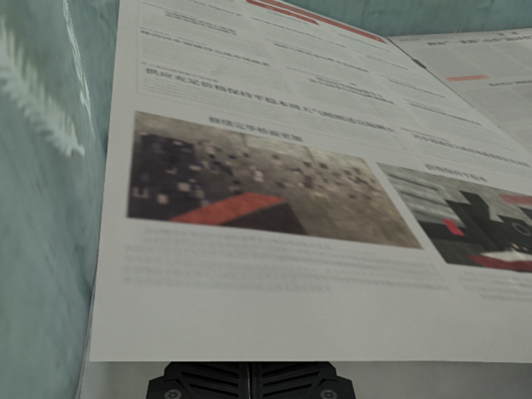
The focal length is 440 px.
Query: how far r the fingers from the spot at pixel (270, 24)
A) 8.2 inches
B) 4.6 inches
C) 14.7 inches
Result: C)
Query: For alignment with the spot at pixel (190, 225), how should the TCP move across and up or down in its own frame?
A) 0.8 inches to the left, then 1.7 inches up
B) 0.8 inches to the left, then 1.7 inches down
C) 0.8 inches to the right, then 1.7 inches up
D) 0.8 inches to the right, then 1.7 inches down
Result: A)
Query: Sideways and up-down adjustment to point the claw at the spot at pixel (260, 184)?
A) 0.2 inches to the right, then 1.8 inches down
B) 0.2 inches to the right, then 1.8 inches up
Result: B)
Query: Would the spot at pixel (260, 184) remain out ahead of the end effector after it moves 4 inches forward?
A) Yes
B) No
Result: B)
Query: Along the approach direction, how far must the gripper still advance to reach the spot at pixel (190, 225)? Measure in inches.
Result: 0.3 inches
